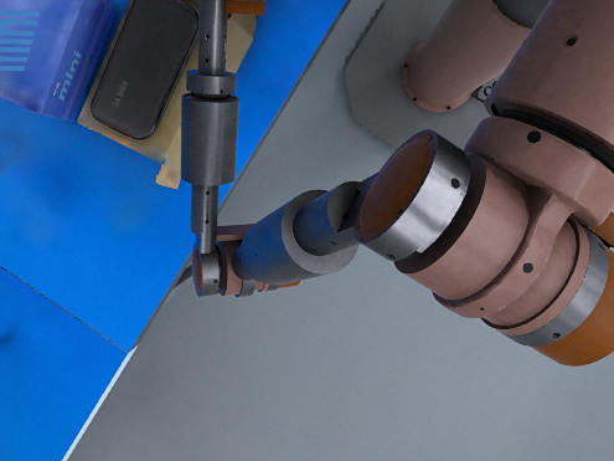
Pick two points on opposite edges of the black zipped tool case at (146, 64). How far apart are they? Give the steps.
Actual size ≈ 10.7 cm
Edge pixels: (112, 50), (179, 79)
Size in pixels = √((179 - 112)² + (79 - 50)²) = 73 px
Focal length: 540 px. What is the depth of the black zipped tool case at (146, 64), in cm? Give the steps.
Depth = focal length · actual size / size in pixels = 540 · 10.7 / 73 = 79.2 cm
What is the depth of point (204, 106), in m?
0.533
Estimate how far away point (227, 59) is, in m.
0.805
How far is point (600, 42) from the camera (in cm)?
26.2
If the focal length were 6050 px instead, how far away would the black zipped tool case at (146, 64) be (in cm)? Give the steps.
Depth = focal length · actual size / size in pixels = 6050 · 10.7 / 73 = 886.8 cm
